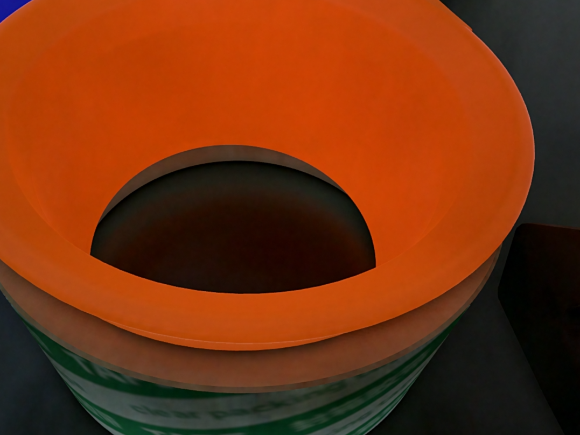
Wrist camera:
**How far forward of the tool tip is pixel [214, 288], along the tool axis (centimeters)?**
~2.1 cm

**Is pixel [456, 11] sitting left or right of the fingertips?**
right

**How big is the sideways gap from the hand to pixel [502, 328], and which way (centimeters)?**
right: 5.6 cm

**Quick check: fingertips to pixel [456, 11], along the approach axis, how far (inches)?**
~6.2 in

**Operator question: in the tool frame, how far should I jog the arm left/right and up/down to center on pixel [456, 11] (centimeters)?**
right: 9.9 cm, then up: 3.7 cm

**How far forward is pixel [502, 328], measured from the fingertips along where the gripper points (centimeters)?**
~1.2 cm

